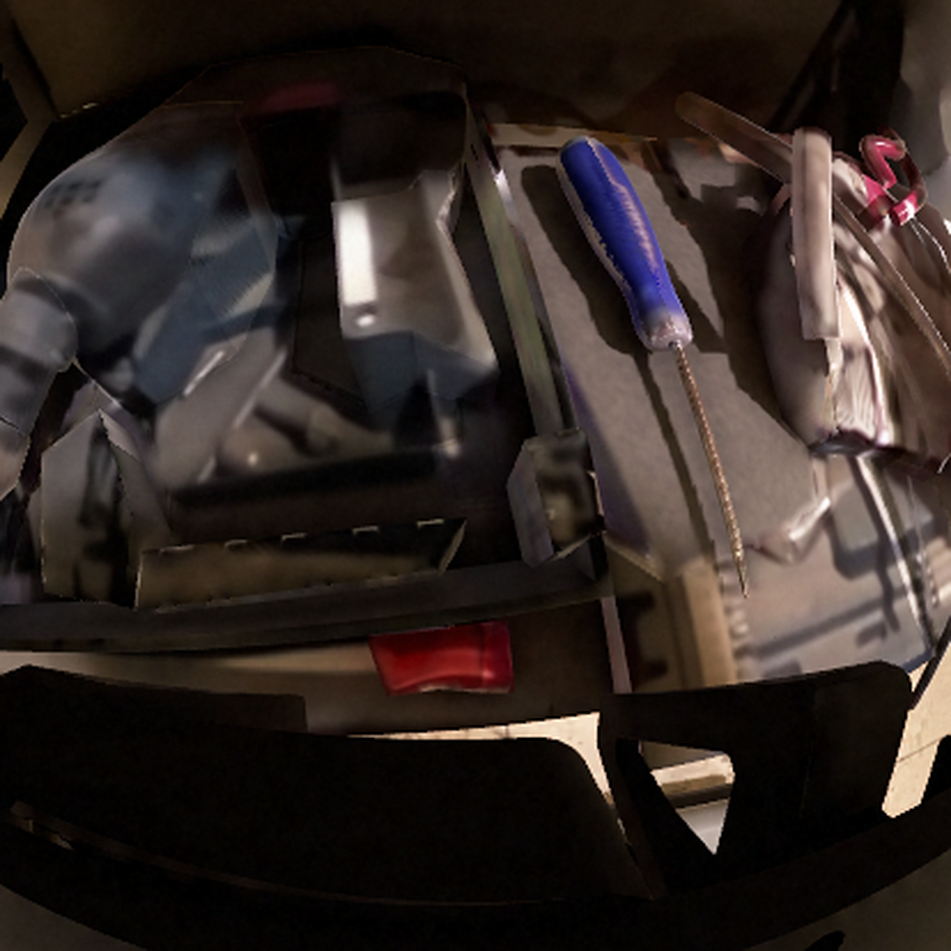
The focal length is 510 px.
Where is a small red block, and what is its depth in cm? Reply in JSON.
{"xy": [469, 660], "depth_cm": 16.6}
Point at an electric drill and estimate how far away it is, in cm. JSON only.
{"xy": [109, 295], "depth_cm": 15.9}
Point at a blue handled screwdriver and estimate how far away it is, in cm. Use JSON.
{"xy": [623, 212], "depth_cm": 17.6}
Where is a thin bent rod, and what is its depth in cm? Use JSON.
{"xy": [908, 302], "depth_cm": 13.8}
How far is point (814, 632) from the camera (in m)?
0.156
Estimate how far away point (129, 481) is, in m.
0.184
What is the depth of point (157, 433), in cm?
21.6
